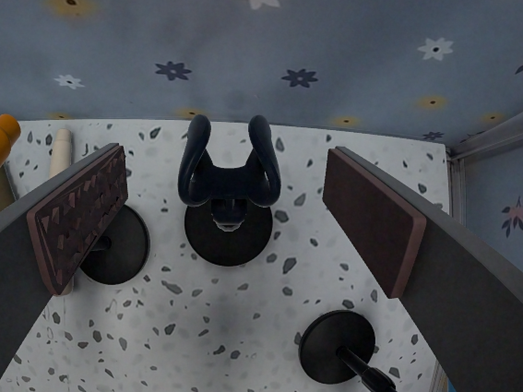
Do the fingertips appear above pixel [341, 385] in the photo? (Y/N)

Y.

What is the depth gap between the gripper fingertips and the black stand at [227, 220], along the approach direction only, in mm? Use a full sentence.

The black stand at [227, 220] lies ahead of the gripper tips, along the gripper axis, by 33 millimetres.

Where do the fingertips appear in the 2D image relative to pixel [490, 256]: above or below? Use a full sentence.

The fingertips appear above pixel [490, 256] in the 2D image.

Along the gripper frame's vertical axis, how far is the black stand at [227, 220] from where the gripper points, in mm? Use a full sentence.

In gripper coordinates, the vertical correction needed to align with the black stand at [227, 220] is 35 millimetres down.

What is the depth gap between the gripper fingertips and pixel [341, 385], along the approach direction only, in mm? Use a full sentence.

Pixel [341, 385] lies ahead of the gripper tips, along the gripper axis, by 134 millimetres.

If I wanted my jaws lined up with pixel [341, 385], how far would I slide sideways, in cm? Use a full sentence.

Lining my fingers up with pixel [341, 385] takes a sideways move of 16.3 centimetres to the right.

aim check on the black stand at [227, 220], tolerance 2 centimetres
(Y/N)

N.

